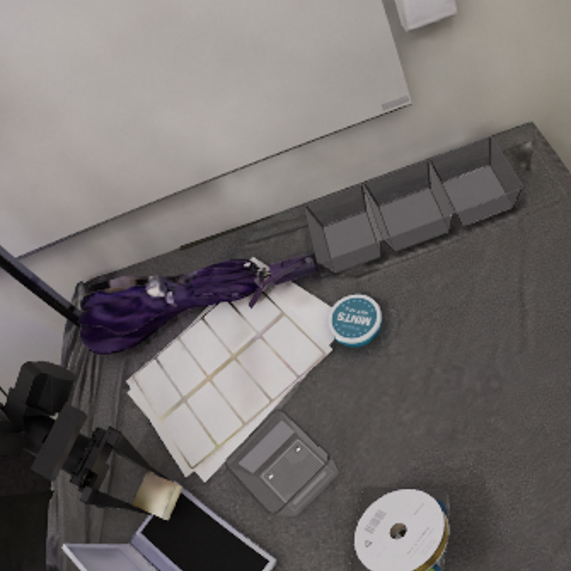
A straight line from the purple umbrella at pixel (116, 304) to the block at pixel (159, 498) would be 13 inches long.
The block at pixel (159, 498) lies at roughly 27 inches from the camera.
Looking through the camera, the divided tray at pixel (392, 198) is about 35 inches away.
